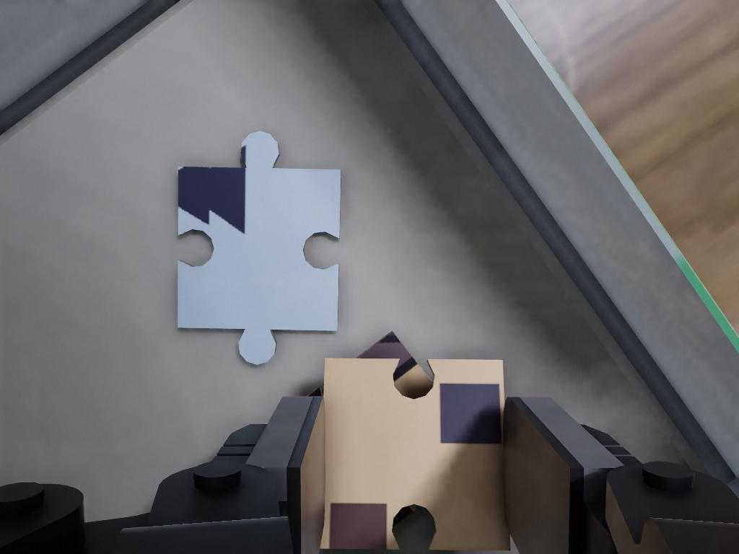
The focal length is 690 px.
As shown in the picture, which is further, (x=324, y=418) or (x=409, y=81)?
(x=409, y=81)

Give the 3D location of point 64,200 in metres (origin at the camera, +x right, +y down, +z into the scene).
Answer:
(-0.061, -0.015, 0.139)

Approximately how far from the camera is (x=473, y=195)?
138mm

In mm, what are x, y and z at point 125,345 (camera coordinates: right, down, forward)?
(-50, 14, 141)

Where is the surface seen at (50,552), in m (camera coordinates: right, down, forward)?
(-0.029, 0.025, 0.063)

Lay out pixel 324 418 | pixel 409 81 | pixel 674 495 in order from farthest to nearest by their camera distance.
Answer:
pixel 409 81 > pixel 324 418 > pixel 674 495

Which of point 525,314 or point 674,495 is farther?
point 525,314

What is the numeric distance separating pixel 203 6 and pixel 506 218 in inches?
2.87

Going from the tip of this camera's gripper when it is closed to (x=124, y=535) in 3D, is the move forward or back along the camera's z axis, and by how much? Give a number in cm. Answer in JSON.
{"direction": "back", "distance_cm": 6.2}

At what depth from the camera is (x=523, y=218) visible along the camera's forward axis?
14.1 cm

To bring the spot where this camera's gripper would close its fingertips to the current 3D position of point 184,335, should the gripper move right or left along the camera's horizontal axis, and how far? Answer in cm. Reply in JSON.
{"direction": "left", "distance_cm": 4.5}

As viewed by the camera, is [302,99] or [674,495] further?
[302,99]

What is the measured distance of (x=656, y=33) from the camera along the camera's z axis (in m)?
0.142

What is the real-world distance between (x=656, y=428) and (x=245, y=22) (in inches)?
4.57

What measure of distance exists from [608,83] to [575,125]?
5.6 centimetres

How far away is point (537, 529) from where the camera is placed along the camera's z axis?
95mm

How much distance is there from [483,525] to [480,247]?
0.053 m

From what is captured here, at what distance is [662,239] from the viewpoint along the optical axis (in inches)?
3.69

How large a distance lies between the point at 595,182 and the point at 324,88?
0.059 meters

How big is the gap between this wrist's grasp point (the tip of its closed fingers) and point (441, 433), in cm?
1.1

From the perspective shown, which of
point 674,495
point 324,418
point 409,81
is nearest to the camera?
point 674,495

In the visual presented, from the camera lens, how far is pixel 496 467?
0.390 ft

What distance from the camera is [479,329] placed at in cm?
14.0

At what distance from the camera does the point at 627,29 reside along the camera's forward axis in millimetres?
142

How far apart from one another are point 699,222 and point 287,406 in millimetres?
96

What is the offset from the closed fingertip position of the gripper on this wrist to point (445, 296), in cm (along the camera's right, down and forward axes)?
(0.8, -2.7, 2.9)

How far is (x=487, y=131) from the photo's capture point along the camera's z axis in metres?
0.143
